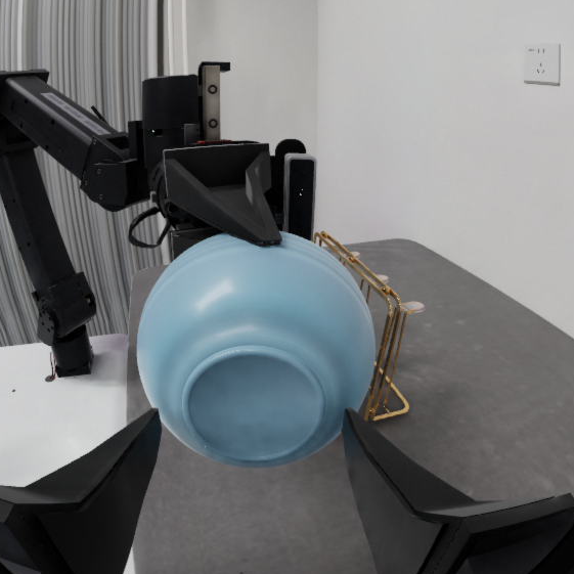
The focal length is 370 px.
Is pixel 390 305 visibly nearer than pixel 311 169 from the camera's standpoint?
No

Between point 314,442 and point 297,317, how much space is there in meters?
0.055

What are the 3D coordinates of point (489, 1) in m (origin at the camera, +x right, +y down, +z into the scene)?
(0.468, -0.635, 0.581)

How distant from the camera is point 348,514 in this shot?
1.059 feet

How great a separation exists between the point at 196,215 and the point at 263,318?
74mm

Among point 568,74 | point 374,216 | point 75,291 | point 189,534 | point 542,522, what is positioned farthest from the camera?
point 374,216

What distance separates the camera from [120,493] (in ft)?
0.276

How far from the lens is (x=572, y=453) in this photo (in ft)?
1.158

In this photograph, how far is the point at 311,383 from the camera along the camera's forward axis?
0.132 meters

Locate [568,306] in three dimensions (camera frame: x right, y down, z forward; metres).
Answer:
(0.559, 0.042, 0.597)

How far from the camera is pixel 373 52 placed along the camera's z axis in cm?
104.5

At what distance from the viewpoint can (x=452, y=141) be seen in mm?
835

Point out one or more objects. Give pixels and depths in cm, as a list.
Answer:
- gold wire cup rack (385, 291): 37.7 cm
- blue bowl (257, 374): 13.1 cm

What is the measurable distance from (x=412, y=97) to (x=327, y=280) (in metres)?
1.012

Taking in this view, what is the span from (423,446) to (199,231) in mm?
366

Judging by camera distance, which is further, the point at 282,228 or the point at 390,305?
the point at 390,305

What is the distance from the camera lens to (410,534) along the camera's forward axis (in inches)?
2.76

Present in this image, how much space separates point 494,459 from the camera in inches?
14.51
